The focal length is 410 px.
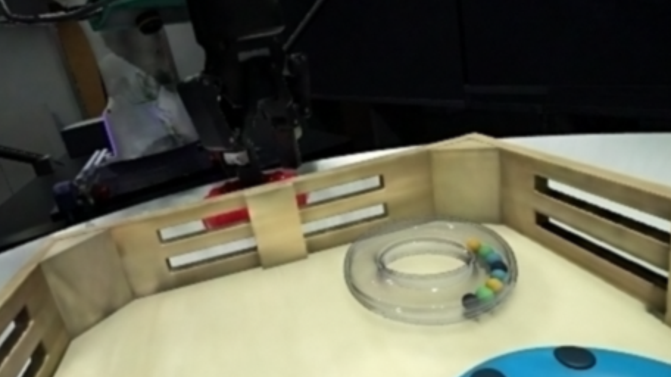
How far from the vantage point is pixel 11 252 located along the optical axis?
0.365 meters

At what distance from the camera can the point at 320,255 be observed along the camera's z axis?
27.0 centimetres

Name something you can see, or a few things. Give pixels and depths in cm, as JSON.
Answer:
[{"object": "clear donut toy", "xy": [370, 252], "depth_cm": 22.2}]

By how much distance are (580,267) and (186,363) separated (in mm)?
197

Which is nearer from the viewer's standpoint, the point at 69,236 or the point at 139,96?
the point at 69,236

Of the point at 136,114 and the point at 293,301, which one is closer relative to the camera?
the point at 293,301

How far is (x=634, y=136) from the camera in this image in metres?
0.399

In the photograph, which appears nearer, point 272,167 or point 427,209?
point 427,209

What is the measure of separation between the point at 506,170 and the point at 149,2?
0.977ft

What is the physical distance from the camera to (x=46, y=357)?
18.9 centimetres

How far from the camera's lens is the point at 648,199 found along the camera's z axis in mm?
179

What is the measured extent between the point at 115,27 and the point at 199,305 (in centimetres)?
25.4

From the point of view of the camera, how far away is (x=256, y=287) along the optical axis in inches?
9.59

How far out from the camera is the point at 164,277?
0.821 ft

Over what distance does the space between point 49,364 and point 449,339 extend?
0.191 m

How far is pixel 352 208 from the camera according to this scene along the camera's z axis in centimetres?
27.3

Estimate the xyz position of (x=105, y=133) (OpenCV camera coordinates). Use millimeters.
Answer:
(-704, -167, 1164)

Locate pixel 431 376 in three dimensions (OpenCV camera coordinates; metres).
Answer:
(0.035, 0.072, 0.169)
